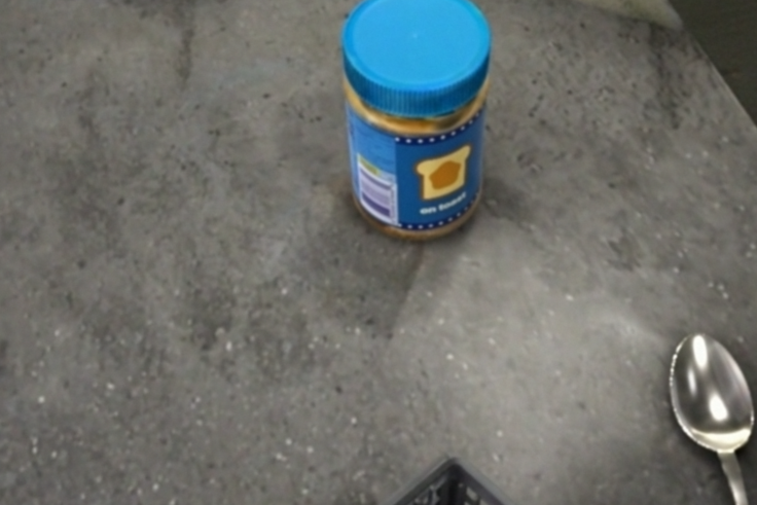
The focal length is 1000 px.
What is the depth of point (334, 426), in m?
0.49
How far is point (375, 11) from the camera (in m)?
0.49
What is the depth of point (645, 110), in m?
0.62
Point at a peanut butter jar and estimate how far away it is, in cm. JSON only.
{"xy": [390, 178], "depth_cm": 51.6}
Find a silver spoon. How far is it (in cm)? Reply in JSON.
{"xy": [719, 388], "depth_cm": 50.0}
